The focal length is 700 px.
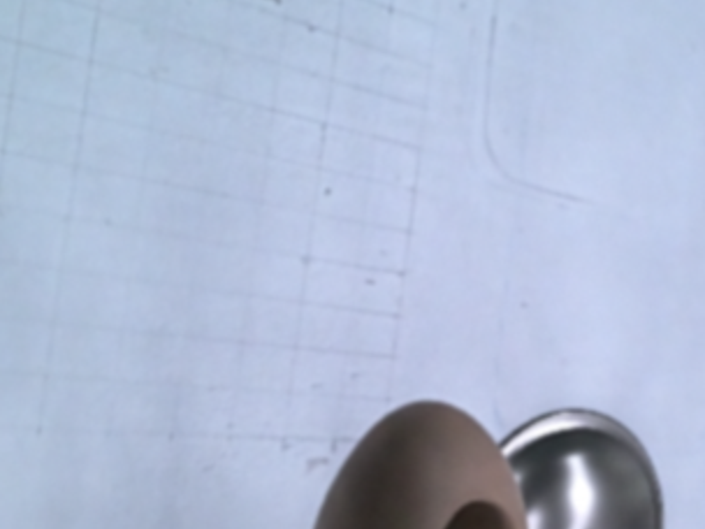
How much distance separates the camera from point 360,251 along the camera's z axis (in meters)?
0.318

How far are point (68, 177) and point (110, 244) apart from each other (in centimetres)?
2.8

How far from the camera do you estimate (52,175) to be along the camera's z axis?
0.267 metres

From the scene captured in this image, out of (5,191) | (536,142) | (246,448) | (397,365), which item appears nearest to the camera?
(5,191)

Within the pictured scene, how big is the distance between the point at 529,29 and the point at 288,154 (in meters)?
0.147

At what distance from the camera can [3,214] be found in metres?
0.260

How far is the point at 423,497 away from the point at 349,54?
0.289 meters

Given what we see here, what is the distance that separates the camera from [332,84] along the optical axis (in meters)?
0.314

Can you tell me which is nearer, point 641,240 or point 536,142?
point 536,142

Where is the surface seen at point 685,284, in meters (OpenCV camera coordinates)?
(0.196, 0.012, 0.406)

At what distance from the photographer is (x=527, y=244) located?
357mm

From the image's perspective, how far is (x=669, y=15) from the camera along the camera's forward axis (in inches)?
15.77

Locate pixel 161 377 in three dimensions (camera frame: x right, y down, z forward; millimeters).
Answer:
(-75, 45, 281)

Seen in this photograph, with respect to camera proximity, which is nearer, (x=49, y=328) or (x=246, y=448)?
(x=49, y=328)

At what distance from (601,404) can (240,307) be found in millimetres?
210

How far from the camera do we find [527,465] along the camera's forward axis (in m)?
0.346

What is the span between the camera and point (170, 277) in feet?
0.930

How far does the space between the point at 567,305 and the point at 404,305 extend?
0.098 meters

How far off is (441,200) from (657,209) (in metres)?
0.144

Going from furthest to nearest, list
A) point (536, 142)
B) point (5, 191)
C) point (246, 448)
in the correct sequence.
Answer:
point (536, 142) > point (246, 448) > point (5, 191)

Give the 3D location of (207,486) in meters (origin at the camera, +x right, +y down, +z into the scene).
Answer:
(-0.059, 0.091, 0.288)

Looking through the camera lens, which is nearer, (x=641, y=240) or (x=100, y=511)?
(x=100, y=511)

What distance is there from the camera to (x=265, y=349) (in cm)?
29.9
